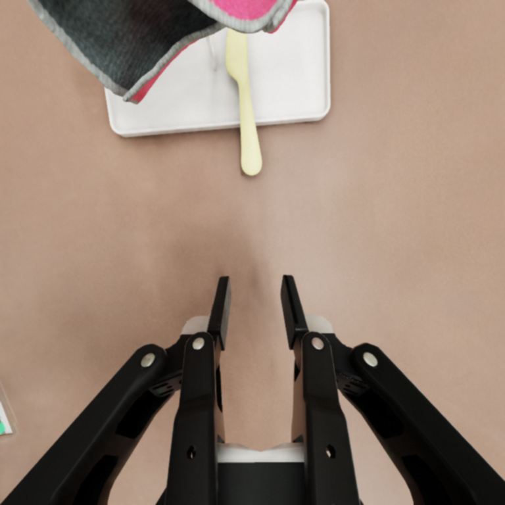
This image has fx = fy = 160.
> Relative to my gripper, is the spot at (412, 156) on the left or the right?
right
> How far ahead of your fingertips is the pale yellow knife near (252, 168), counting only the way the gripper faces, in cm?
12
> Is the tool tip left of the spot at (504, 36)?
Yes
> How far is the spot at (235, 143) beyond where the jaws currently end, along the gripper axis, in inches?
6
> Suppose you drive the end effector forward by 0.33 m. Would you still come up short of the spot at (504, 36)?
No
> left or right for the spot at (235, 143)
left
